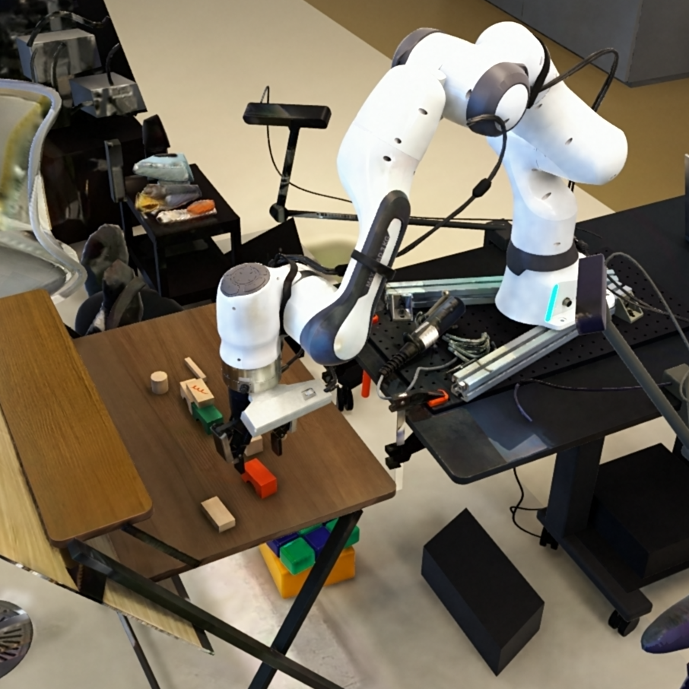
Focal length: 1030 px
Input: Would you say the red arch block @ <258, 473> lies more than 2 metres from where the camera is?
[1] Yes [2] No
Output: 2
Input: How far away from the viewer does the spot at pixel <392, 592> sit?
[1] 2.38 metres [2] 1.60 metres
Output: 1
Input: Looking at this photo, is the spot at pixel <495, 303> farther from the camera than the wooden block @ <224, 521>?
[1] Yes [2] No
Output: 1
